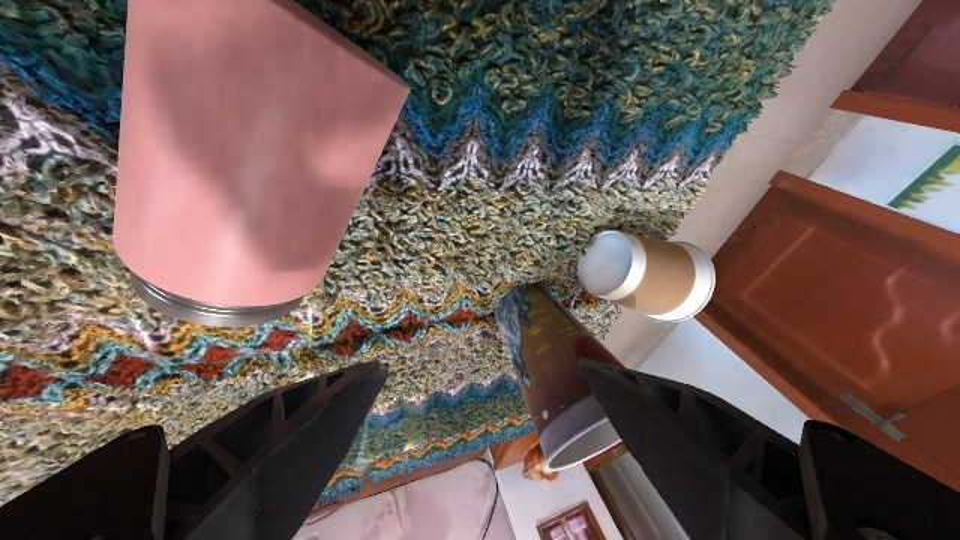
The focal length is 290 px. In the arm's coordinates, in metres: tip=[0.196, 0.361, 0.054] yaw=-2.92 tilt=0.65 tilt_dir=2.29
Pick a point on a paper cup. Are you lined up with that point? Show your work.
Paper cup: pixel (629, 261)
Going straight down, the gripper lands at: (428, 236)
Gap right in the image ≈ 0.137 m
Gap up in the image ≈ -0.027 m
Image right, in the arm's axes = (cos(yaw), sin(yaw)) = (cos(-2.92), sin(-2.92)) = (-0.976, -0.220)
Image up, in the arm's axes = (-sin(yaw), cos(yaw)) = (0.220, -0.976)
Move = gap right * image right + gap up * image up = 0.137 * (-0.976, -0.220) + (-0.027) * (0.220, -0.976) = (-0.140, -0.004) m
Target = tip + move = (0.196, 0.361) + (-0.140, -0.004) = (0.056, 0.357) m
Distance to move = sqrt((-0.140)^2 + (-0.004)^2) = 0.140 m
Lined up (within 0.02 m)? 0.140 >= 0.02, so no
